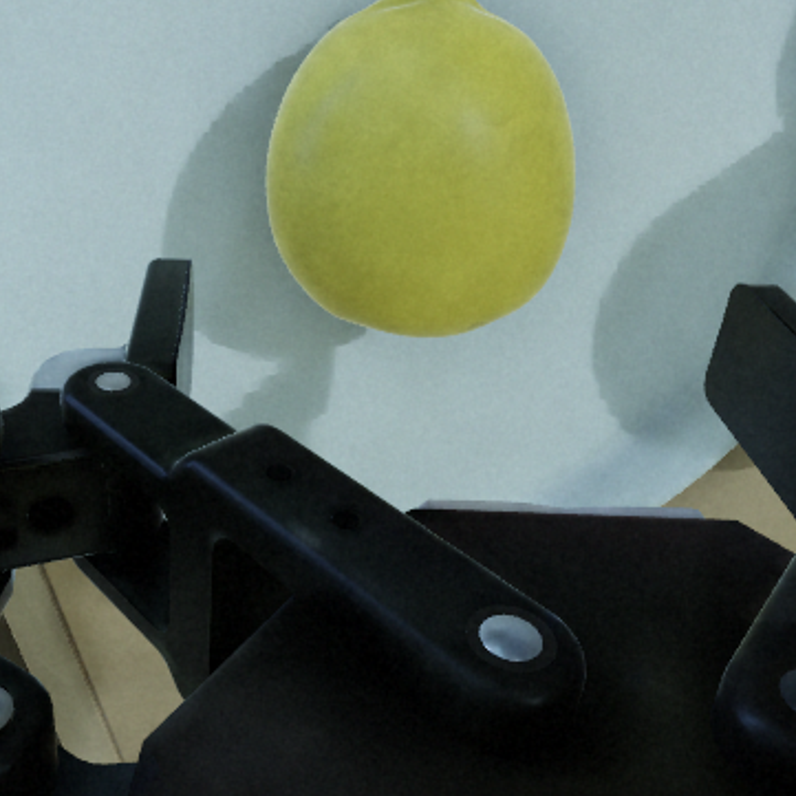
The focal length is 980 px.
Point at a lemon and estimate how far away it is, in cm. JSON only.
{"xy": [435, 120], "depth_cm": 18.8}
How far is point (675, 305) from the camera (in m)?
0.27
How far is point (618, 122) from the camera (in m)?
0.24
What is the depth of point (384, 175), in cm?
19.1
